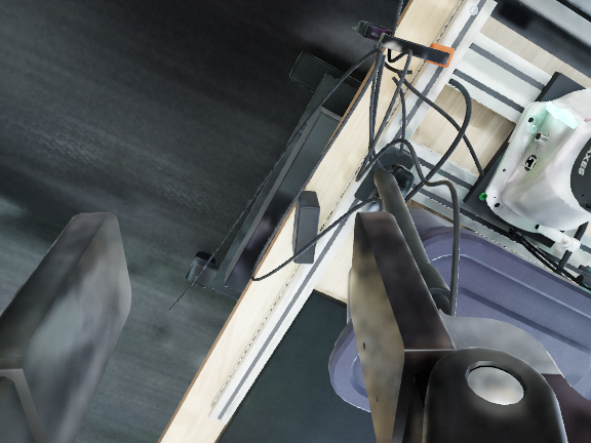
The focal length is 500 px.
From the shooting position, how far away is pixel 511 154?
732 millimetres

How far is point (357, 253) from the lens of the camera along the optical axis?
87 mm

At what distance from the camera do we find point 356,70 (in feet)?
4.688

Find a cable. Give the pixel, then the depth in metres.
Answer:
[454,274], 0.408 metres

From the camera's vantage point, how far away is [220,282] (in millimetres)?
1554

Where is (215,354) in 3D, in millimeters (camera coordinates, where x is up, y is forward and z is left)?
(-248, 920, 149)

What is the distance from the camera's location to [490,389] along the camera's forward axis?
47 mm

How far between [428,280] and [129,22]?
121.0cm

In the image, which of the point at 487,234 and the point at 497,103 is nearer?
the point at 497,103

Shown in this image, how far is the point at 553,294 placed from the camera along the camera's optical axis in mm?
621

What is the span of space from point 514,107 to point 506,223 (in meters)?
0.178

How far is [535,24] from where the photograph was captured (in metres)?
0.864

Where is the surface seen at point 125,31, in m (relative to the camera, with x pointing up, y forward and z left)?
(0.523, 1.348, 0.468)

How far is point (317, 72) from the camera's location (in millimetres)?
1315

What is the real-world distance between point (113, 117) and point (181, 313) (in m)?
0.715

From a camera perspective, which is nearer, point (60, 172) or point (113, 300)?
point (113, 300)

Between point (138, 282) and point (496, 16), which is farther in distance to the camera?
point (138, 282)

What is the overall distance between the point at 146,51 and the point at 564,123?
1104 millimetres
